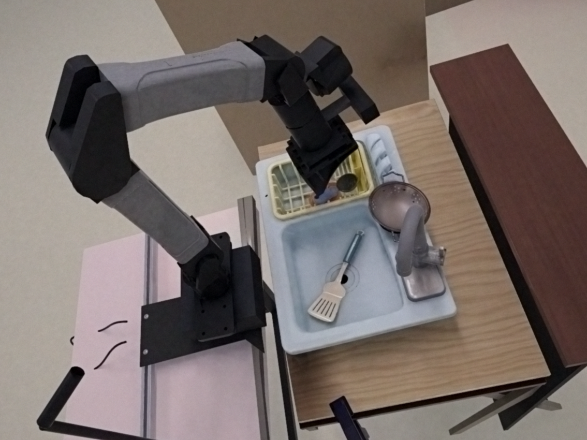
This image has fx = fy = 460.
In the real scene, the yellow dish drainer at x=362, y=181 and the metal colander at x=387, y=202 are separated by 3.5 inches, point to point.
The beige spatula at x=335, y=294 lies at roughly 31.2 inches from the camera.
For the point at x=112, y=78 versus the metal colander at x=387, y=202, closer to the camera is the point at x=112, y=78.
